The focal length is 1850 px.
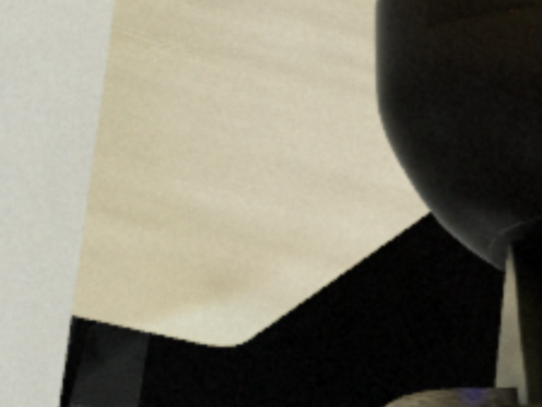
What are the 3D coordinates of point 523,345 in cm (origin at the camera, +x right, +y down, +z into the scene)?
(2.0, 1.1, 14.8)

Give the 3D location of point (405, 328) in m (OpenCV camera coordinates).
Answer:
(0.060, 0.055, 0.818)

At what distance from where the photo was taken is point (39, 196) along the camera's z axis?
0.934ft

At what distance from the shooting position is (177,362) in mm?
844

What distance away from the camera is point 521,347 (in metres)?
0.15

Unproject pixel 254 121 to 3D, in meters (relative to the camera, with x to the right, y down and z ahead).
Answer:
(-0.004, -0.021, 0.468)

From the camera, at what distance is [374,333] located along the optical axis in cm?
82.1

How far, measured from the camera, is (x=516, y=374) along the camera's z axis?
150 mm

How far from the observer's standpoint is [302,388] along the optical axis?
81.7 centimetres

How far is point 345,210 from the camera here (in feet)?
1.69

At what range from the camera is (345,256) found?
54.7 centimetres

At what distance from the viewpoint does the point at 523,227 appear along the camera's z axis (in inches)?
6.45
